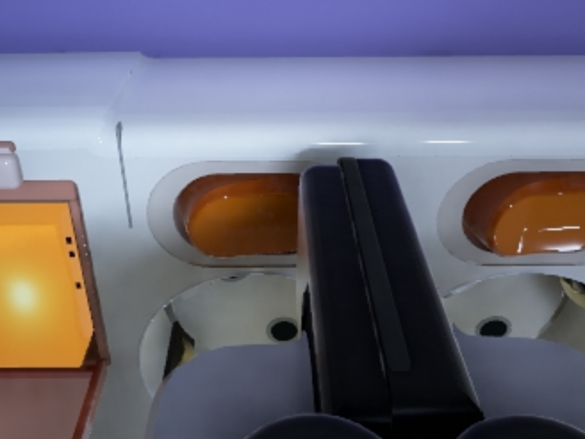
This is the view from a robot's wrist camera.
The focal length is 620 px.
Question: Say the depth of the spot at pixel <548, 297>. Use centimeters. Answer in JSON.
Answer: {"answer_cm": 12.2}

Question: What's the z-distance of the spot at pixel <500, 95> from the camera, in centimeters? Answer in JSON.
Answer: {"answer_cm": 9.5}

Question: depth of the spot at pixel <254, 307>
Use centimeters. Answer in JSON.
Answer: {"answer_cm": 12.1}

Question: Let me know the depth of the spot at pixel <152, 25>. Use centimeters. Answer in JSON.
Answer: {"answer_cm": 11.2}

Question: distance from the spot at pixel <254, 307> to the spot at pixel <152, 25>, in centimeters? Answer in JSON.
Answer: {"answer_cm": 5.7}

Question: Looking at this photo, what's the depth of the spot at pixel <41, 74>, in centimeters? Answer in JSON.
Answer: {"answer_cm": 10.0}

